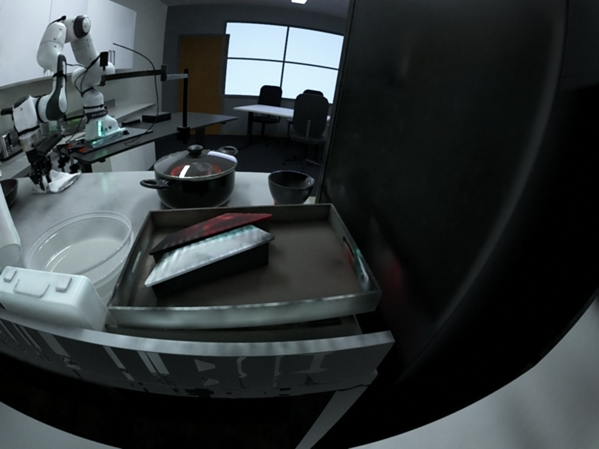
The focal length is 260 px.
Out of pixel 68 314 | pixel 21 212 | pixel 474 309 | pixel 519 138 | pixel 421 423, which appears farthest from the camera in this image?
pixel 421 423

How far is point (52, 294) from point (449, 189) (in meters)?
0.560

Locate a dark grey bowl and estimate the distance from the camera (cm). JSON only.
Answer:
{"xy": [292, 184], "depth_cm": 78.6}

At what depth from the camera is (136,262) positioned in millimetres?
405

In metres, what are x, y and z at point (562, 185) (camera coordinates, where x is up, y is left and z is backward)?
(0.050, -0.338, -0.216)

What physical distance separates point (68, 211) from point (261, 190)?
650 mm

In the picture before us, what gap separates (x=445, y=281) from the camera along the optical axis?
0.328m

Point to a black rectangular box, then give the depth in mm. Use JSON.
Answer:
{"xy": [240, 259], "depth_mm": 418}

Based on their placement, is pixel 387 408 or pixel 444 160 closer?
pixel 444 160

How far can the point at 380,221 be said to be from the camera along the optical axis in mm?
523

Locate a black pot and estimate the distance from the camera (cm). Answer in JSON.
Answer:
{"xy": [222, 189], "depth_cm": 68.4}

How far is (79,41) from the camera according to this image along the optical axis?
0.655m

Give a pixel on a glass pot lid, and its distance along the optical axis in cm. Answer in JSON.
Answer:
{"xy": [214, 162], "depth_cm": 67.6}

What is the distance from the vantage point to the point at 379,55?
489 millimetres

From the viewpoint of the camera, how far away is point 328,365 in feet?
0.995

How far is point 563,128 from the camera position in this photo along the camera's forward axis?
16.8 centimetres

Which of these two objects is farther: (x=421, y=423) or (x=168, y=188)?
(x=421, y=423)

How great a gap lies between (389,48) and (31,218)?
1102mm

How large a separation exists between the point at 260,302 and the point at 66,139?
199.3 cm

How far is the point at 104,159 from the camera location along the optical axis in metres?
0.963

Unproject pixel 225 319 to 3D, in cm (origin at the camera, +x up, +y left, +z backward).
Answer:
(-13.0, 10.1, -33.4)
